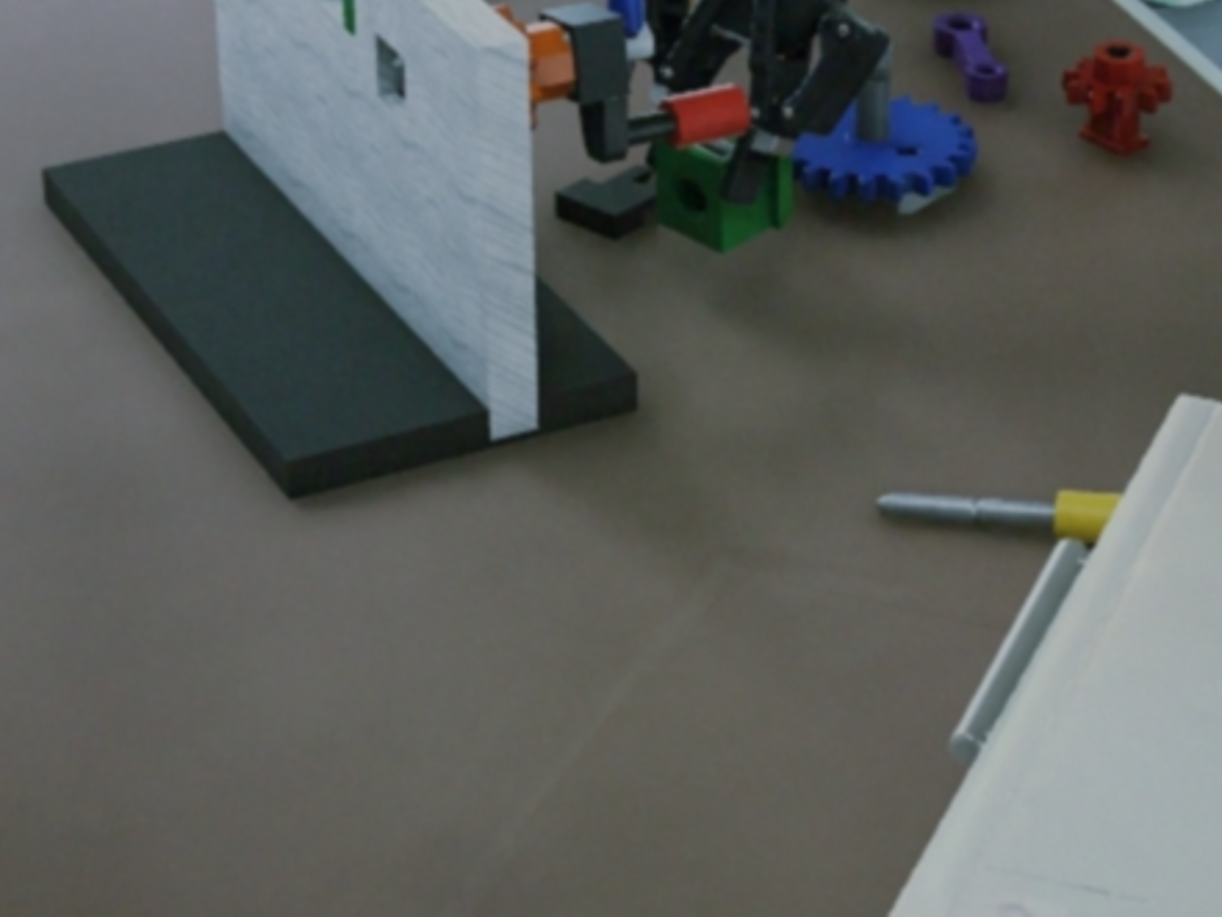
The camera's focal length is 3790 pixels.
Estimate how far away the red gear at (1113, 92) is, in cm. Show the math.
Real size ≈ 5.6 cm
Edge pixels: (1089, 141), (1136, 47)
Apparent size = √((1136 − 1089)² + (141 − 47)²) = 105 px
Depth = focal length × real size / apparent size = 3790 × 5.6 / 105 = 202.1 cm
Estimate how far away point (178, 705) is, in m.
1.521
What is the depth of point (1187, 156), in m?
1.977
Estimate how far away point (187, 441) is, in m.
1.701
